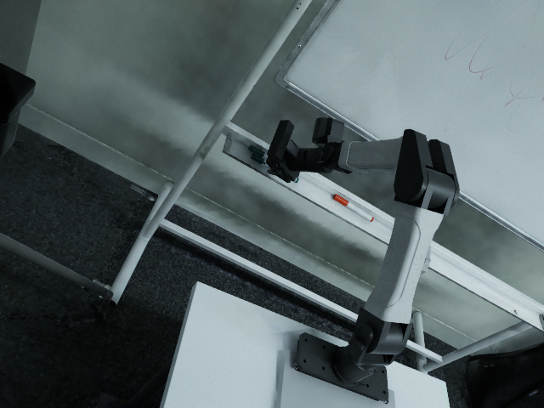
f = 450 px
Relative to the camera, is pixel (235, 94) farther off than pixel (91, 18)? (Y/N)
N
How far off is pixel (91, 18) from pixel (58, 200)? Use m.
0.6 m
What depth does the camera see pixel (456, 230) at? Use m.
1.7 m
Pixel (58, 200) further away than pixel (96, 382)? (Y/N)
Y
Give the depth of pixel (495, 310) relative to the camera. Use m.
2.0 m
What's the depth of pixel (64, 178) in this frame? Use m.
1.6 m
